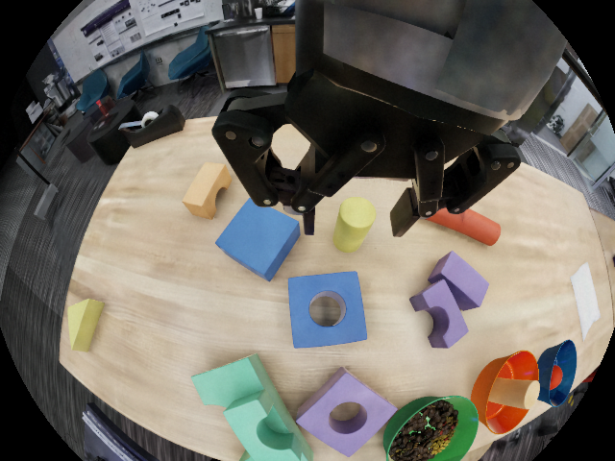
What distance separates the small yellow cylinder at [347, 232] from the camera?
231 millimetres
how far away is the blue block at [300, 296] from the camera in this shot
221 millimetres
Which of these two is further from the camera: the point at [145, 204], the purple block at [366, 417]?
the point at [145, 204]
